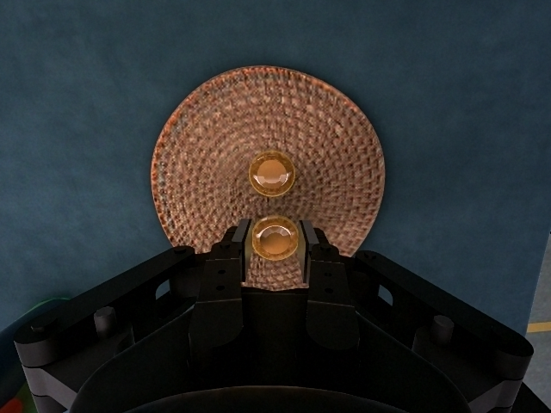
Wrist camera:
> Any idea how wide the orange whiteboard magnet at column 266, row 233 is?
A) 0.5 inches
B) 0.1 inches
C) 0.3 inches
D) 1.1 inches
D)
